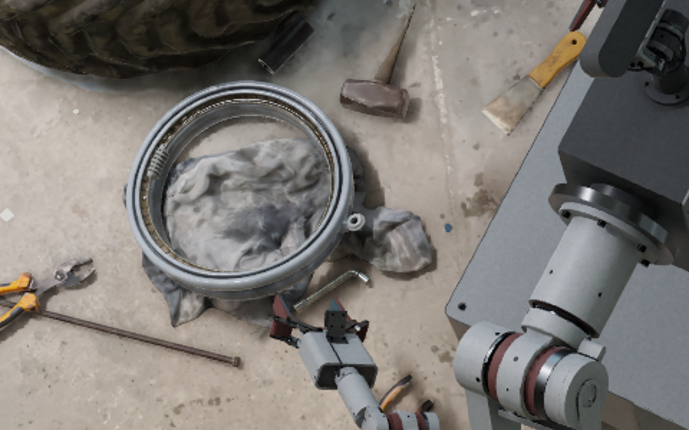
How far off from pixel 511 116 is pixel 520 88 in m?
0.046

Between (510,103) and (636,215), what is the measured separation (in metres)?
0.971

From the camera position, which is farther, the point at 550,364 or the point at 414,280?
the point at 414,280

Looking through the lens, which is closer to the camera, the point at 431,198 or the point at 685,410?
the point at 685,410

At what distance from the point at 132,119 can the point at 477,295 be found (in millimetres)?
815

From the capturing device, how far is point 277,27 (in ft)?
15.178

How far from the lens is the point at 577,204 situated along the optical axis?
11.841 feet

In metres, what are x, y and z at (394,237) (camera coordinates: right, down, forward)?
(0.072, 0.032, 4.451)

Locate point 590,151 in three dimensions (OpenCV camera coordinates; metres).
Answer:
(0.288, -0.075, 3.583)

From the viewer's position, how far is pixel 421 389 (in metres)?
4.406

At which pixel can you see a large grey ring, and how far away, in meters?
[180,126], 4.551 meters

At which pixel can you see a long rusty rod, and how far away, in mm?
[116,330], 4500 mm

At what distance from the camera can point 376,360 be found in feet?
14.538

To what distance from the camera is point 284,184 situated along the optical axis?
4519 millimetres

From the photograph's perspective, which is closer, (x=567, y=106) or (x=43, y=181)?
(x=567, y=106)

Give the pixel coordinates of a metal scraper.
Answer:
(530, 91)

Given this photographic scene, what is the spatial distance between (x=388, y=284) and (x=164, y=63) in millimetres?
468

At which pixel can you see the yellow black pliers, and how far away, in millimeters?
(56, 280), 4537 millimeters

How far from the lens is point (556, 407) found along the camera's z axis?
3537 millimetres

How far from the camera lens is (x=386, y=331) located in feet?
14.575

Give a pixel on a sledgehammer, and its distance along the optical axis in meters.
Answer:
[371,92], 4.524 meters

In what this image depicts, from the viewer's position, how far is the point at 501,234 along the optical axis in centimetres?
404.1
